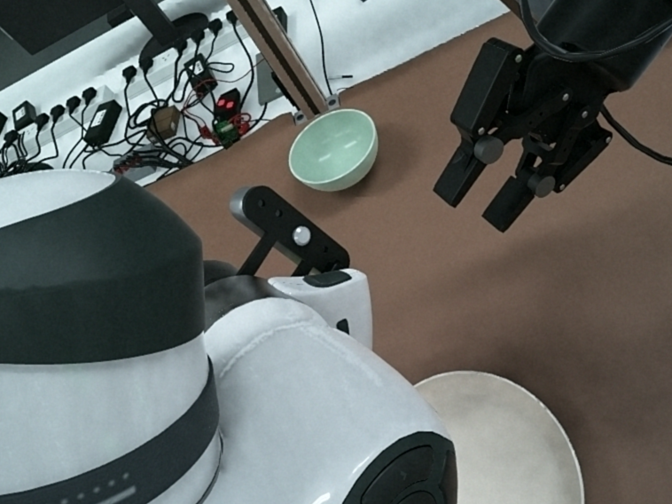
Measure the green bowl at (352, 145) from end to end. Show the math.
True size ≈ 13.4 cm
Edge pixels: (304, 182), (369, 117)
Size in the image = √((369 - 304)² + (182 - 117)²) = 92 px
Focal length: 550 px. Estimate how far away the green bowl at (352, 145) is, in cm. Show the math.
Distance = focal length · true size / size in the image = 550 · 13.4 / 92 = 80.1 cm
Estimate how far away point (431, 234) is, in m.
0.69
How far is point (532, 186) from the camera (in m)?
0.39
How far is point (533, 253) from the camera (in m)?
0.61
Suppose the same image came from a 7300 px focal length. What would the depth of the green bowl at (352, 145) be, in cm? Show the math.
Distance = focal length · true size / size in the image = 7300 · 13.4 / 92 = 1063.3 cm
